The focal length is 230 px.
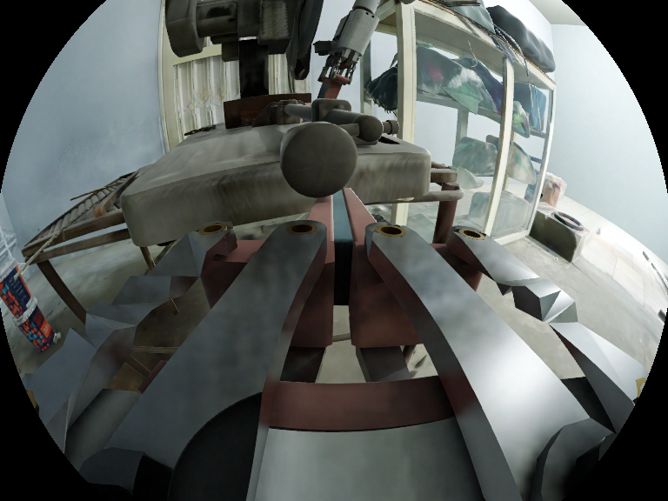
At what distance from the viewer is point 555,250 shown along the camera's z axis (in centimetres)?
107.2

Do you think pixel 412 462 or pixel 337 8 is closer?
pixel 412 462

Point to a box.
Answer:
(548, 226)

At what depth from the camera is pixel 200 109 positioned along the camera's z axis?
1.18 metres

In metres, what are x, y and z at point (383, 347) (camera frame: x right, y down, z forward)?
(0.012, 0.023, 0.051)

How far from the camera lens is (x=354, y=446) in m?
0.01

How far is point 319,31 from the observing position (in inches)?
44.81

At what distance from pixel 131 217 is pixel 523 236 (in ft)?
5.93

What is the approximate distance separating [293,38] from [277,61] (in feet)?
3.87

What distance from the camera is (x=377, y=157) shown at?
0.558 ft

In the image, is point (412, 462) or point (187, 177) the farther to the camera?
point (187, 177)

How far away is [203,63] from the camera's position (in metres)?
1.02

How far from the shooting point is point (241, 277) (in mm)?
27

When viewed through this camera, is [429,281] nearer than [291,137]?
Yes

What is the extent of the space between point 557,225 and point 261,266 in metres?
1.80

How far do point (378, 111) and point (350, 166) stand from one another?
1903 mm

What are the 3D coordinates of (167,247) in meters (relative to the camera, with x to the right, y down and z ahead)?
(-1.009, -0.018, 1.166)

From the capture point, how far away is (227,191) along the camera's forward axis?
143 mm
